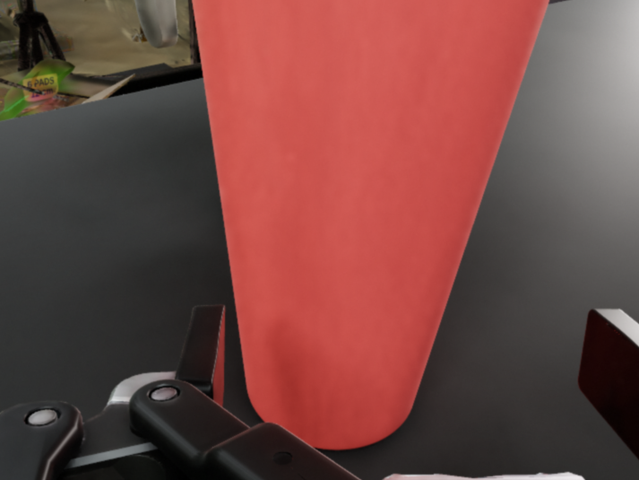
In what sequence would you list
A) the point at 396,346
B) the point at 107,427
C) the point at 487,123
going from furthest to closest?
the point at 396,346 → the point at 487,123 → the point at 107,427

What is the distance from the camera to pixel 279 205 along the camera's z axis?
160mm

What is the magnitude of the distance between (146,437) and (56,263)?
209 millimetres

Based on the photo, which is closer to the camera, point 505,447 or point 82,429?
point 82,429

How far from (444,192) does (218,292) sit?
14.7 cm

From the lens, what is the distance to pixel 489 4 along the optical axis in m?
0.130

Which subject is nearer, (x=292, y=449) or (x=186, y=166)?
(x=292, y=449)

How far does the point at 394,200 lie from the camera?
154mm

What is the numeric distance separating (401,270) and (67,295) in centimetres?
16.5

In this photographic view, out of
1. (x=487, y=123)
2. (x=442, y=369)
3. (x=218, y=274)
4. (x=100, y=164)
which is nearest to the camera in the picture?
(x=487, y=123)

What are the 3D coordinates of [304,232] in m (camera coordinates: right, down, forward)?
(-0.004, -0.002, 0.162)

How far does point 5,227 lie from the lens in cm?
31.4

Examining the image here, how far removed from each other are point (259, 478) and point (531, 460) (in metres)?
0.160

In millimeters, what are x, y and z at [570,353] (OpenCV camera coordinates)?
(97, 44, 264)

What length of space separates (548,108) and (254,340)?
35.2cm

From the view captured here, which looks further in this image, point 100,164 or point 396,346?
point 100,164

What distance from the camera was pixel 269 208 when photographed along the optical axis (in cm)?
16.3

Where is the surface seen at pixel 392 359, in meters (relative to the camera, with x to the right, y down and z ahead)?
(0.021, 0.034, 0.193)

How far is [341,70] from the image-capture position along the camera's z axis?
0.134 m

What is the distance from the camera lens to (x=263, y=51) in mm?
137

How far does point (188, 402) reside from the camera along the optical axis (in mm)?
108

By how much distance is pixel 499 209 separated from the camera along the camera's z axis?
1.160 ft

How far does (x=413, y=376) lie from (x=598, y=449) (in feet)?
0.230
